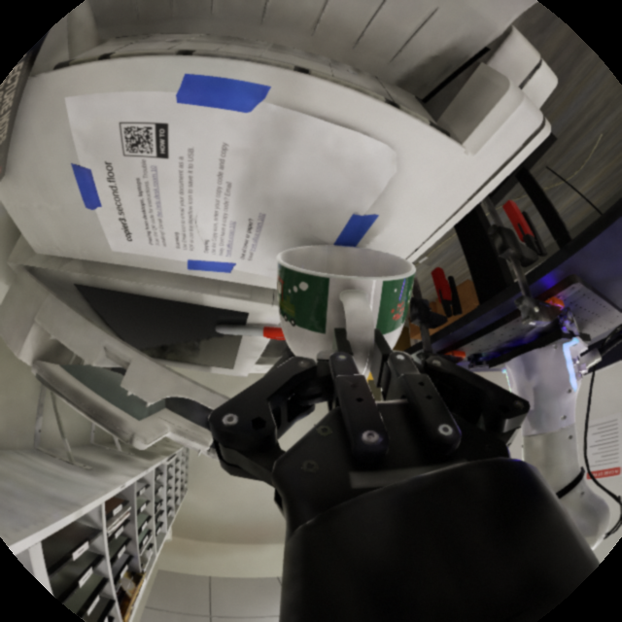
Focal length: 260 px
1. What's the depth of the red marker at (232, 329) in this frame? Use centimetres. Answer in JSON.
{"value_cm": 43}
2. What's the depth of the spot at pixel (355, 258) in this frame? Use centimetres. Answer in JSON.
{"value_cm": 28}
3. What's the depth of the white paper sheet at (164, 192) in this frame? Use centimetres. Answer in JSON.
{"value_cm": 20}
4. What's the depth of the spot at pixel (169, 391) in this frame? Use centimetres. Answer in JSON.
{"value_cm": 29}
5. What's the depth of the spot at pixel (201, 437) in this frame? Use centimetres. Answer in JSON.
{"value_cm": 45}
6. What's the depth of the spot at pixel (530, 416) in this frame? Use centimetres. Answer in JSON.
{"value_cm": 31}
